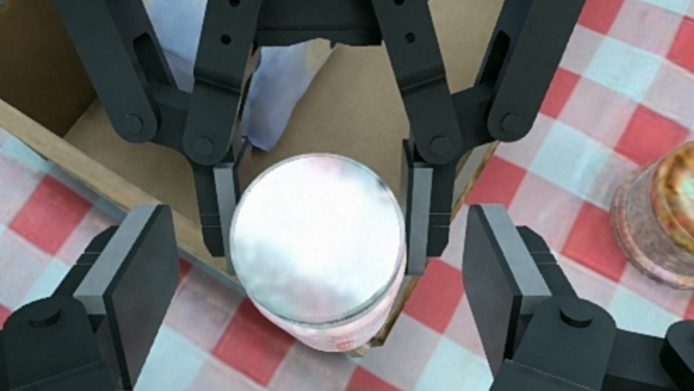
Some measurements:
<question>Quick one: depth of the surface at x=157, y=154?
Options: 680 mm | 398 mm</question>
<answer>398 mm</answer>
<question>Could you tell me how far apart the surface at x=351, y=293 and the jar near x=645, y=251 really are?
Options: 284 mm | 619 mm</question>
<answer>284 mm</answer>
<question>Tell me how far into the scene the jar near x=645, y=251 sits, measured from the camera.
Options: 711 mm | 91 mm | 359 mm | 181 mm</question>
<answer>359 mm</answer>
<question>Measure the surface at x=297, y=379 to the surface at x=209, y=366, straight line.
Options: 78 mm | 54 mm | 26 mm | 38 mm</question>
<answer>54 mm</answer>
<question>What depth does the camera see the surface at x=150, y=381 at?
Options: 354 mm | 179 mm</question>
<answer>354 mm</answer>
